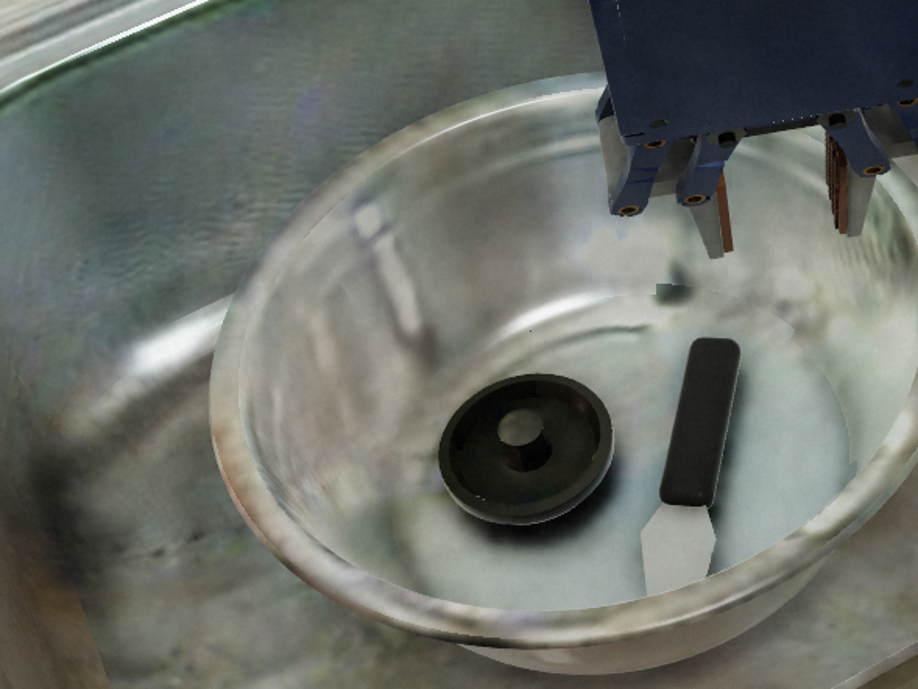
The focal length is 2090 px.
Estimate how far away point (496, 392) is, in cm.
75.4
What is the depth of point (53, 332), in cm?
77.2
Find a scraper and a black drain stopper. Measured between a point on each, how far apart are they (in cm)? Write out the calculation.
Scraper: pixel (706, 385), depth ≈ 74.1 cm
Black drain stopper: pixel (566, 449), depth ≈ 73.7 cm
Offset in the image plane ≈ 5.4 cm
Depth offset = 74.1 − 73.7 = 0.4 cm
Total distance = √(offset in the image plane² + depth offset²) = √(5.4² + 0.4²) = 5.4 cm
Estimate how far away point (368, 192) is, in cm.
74.5
